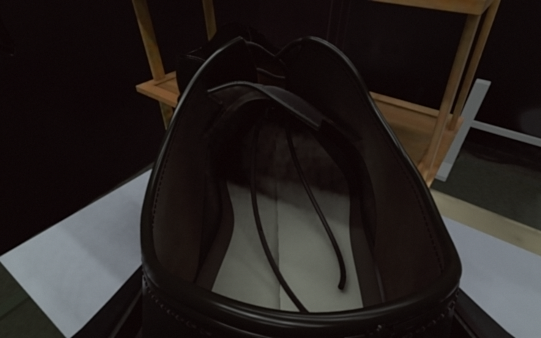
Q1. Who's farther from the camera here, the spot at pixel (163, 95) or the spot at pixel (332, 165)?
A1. spot at pixel (163, 95)

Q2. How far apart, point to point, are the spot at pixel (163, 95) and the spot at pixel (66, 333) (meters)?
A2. 0.351

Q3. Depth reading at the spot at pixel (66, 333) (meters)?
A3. 0.395

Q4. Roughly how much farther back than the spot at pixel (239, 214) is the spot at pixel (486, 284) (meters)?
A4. 0.286

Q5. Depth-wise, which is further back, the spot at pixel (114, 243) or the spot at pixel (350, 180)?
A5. spot at pixel (114, 243)

